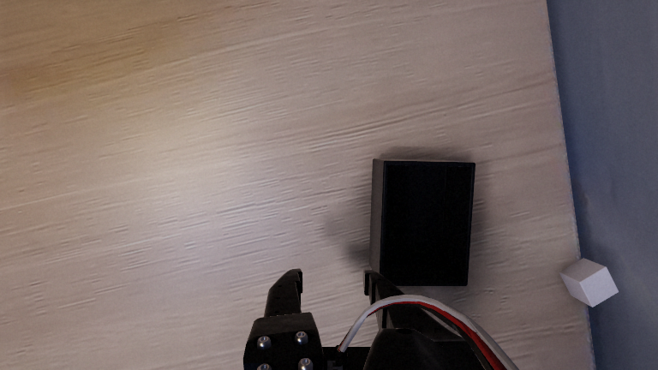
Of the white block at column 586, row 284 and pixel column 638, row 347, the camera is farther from pixel column 638, row 347.
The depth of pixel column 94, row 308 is 22.6 centimetres.
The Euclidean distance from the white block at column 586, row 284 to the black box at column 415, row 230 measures 11.1 centimetres.
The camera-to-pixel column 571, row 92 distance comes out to 28.9 centimetres.
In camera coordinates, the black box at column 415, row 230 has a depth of 22.7 centimetres.
